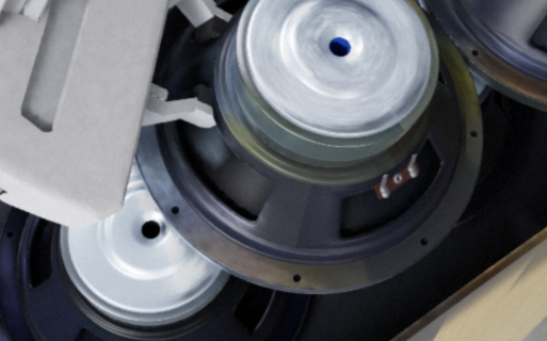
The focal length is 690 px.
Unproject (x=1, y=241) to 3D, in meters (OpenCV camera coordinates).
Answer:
(-0.177, 0.046, 0.451)

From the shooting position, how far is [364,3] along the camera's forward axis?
1.101 ft

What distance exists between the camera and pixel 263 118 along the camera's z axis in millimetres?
321

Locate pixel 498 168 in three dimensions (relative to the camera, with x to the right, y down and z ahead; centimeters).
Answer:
(16.4, -0.1, 50.6)

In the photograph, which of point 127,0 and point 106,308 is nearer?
point 127,0

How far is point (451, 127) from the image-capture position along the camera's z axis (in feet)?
1.280

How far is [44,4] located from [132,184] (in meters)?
0.129

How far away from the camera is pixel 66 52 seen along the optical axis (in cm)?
30.2

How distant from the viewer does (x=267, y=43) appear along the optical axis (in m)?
0.323

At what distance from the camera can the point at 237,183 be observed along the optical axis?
366 mm

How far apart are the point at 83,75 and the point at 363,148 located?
13.0 cm

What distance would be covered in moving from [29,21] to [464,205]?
0.821ft

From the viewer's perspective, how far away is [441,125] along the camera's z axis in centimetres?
37.8

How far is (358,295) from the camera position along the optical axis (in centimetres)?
47.6

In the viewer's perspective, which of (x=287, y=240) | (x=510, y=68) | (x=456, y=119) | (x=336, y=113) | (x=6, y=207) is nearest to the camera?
(x=336, y=113)

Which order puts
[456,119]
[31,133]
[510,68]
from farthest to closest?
[510,68], [456,119], [31,133]

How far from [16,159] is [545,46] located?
1.035ft

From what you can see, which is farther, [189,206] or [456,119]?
[456,119]

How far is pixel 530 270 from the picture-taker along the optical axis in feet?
1.503

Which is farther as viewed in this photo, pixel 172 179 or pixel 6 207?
pixel 6 207

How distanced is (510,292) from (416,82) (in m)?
0.227

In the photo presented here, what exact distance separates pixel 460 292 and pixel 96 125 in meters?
0.214

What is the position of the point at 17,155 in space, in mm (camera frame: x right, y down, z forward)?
(-103, -6, 278)
